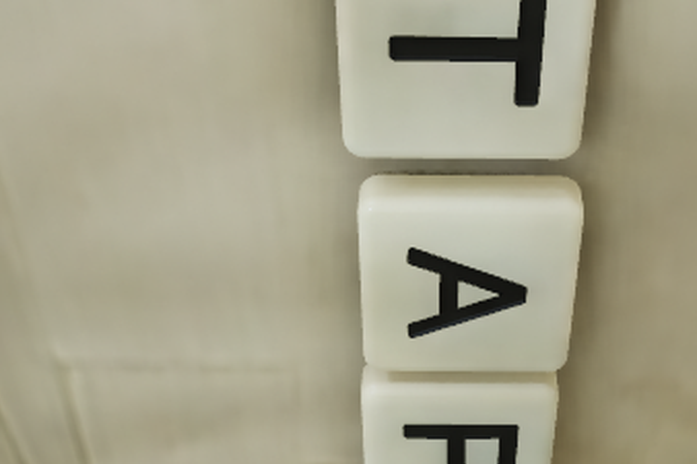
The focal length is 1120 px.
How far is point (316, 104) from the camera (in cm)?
9.2
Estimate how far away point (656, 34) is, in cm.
8.8
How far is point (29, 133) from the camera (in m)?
0.09
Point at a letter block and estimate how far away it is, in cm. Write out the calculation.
Location: (493, 297)
Edges: (360, 273), (577, 273)
Size in pixels = 577 − 360 = 217 px
Actual size ≈ 1.9 cm
Distance from the camera = focal length × actual size ÷ size in pixels = 1120 × 1.9 ÷ 217 = 9.8 cm
